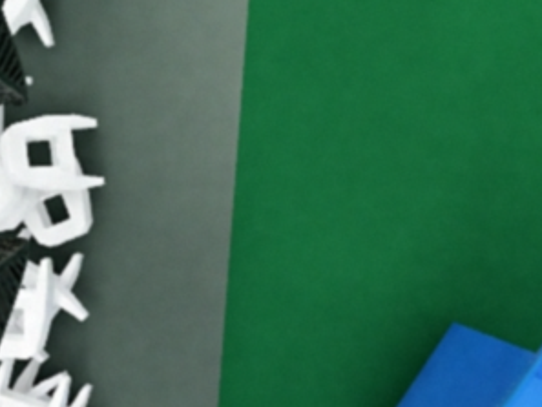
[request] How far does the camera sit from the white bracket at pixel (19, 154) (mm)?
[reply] approx. 225 millimetres
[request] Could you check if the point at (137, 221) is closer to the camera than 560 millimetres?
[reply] yes
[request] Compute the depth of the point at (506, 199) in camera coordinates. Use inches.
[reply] approx. 9.1 inches
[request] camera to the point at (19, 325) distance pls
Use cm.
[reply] approx. 24.0 centimetres
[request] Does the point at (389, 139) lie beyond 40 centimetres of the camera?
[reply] no
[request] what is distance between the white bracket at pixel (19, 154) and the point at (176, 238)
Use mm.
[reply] approx. 54 millimetres
